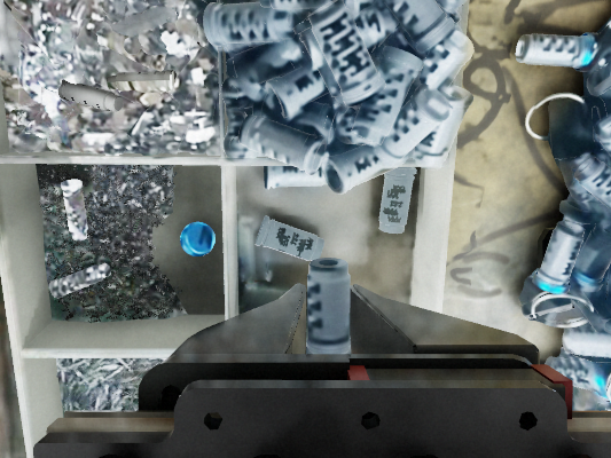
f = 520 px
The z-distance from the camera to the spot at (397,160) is one hundred eighty-nine millimetres.
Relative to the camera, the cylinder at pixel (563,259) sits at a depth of two hundred thirty-six millimetres.
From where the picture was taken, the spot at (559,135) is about two hundred thirty-seven millimetres away.
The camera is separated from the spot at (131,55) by two hundred three millimetres.
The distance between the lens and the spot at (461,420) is sixty-seven millimetres.
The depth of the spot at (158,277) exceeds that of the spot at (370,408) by one hundred eighty-five millimetres.
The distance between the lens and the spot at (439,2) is one hundred seventy-eight millimetres.
